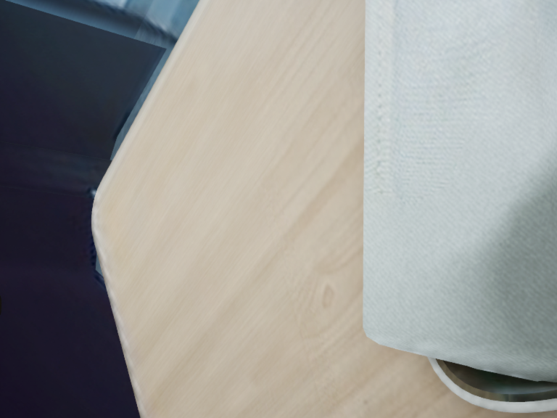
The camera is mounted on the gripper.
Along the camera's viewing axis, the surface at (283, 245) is 30.0 centimeters out.
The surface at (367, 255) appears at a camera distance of 20.2 centimeters.
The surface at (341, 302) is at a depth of 26.7 centimeters.
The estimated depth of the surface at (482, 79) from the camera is 18.4 centimeters.
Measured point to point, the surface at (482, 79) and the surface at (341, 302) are 11.5 centimeters apart.
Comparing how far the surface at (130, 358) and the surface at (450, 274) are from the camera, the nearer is the surface at (450, 274).
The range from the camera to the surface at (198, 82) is 37.6 centimeters.
